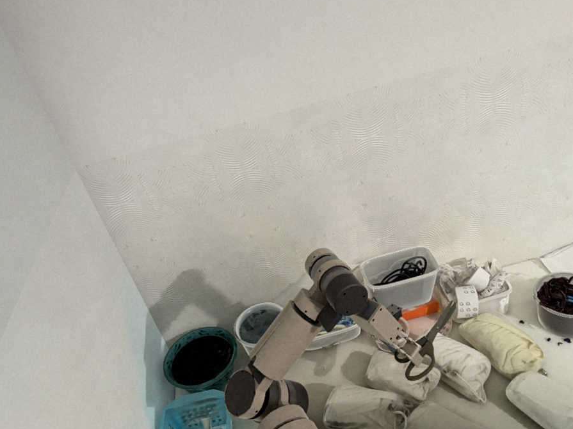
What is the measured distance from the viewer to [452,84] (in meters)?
1.08

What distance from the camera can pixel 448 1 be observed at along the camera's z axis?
990mm

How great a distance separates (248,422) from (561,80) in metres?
1.04

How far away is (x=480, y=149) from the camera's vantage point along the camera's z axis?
46.52 inches

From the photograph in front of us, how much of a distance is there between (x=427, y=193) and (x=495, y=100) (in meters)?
0.26

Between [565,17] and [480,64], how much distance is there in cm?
18.6

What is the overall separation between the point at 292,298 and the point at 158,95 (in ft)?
2.08

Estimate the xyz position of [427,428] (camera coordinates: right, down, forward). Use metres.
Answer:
(0.277, 0.420, 0.997)

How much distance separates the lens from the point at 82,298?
0.92m

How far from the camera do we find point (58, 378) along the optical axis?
0.76 m

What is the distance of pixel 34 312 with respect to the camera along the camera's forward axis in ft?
2.44

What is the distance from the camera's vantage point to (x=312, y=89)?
104.3 cm

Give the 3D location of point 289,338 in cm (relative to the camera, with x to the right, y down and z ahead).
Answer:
(0.4, 19.5, 79.3)

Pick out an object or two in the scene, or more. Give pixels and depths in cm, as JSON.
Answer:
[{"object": "light blue basket", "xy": [185, 404], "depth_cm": 113.1}, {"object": "round green basket", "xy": [221, 380], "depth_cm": 120.6}]

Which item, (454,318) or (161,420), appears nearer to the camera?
(161,420)

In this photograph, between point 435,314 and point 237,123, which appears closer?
point 237,123

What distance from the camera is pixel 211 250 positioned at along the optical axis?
1.22 metres

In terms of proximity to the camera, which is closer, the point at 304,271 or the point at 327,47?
the point at 327,47
